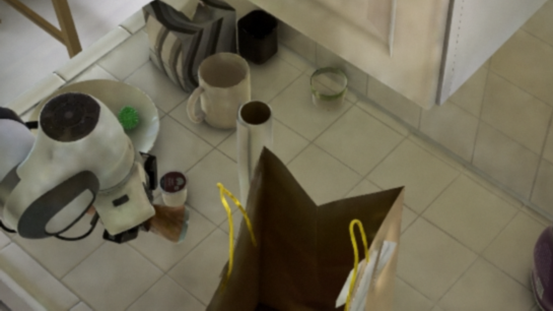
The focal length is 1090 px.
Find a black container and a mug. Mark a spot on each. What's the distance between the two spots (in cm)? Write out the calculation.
Black container: at (258, 35), depth ≈ 195.3 cm
Mug: at (214, 71), depth ≈ 181.6 cm
Difference across the image ≈ 9.5 cm
Depth difference = 195.3 - 181.6 = 13.7 cm
Total distance = √(difference across the image² + depth difference²) = √(9.5² + 13.7²) = 16.7 cm
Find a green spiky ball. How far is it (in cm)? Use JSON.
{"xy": [125, 116], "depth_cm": 178.1}
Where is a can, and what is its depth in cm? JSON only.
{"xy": [159, 225], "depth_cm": 155.1}
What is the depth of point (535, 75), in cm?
154.2
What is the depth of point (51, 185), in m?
1.268
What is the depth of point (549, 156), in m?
1.626
